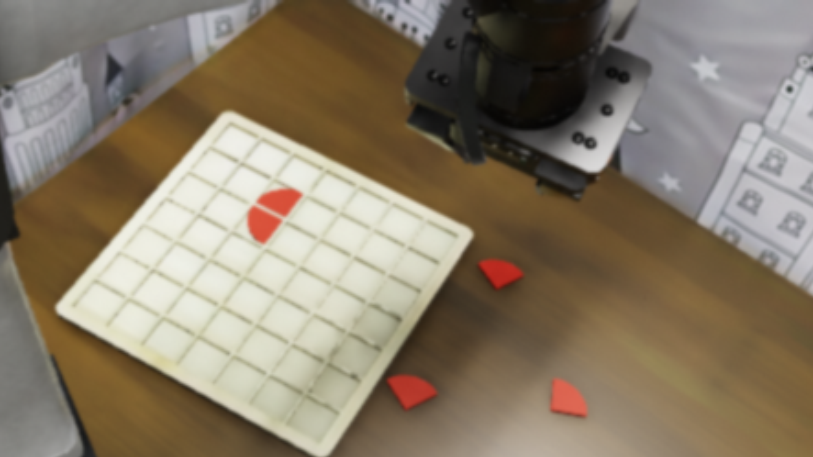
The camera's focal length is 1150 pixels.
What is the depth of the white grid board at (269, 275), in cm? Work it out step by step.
Physical span ≈ 21.9 cm
Opposite edges: (142, 205), (400, 348)
Span in pixels = √((400 - 142)² + (348 - 205)²) = 295 px
Distance from the camera = focal length · physical span / span in pixels = 1150 · 21.9 / 295 = 85.4 cm
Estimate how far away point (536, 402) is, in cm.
79.4
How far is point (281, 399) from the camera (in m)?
0.78
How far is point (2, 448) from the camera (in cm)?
52.2
